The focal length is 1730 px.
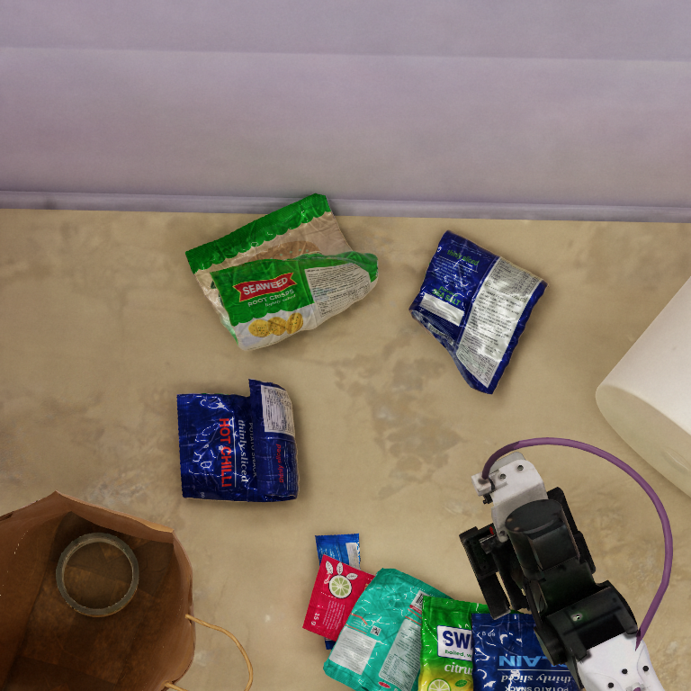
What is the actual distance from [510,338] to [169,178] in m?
0.43

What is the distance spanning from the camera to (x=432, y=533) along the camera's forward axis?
194.6 centimetres

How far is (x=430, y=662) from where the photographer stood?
187.0cm

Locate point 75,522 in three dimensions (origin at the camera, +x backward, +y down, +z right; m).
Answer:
(-1.940, 0.198, -0.303)

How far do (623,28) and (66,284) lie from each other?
76.5cm

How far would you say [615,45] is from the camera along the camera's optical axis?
1.63m

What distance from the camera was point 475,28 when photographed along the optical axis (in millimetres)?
1605

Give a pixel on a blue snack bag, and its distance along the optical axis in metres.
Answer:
(482, 300), 1.981 metres

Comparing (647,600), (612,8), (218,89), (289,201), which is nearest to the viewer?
(612,8)

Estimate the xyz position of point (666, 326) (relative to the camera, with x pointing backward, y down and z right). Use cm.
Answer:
(-178.8, -2.0, 33.2)

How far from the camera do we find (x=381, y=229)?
204.2 cm

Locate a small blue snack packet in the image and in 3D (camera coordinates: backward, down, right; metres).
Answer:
[349, 553], at (-1.932, 0.233, 0.005)

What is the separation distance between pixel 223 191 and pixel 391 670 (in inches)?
23.28

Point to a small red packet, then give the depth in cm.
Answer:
(327, 614), 189.3 cm

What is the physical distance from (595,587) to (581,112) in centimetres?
49.2

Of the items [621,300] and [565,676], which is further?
[621,300]

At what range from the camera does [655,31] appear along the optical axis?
1596 millimetres

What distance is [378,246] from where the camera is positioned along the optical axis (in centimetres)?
203.7

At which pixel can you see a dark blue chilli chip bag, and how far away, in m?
[226, 456], 1.935 m

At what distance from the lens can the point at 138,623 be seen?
1.92 metres

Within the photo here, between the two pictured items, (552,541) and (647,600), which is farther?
(647,600)
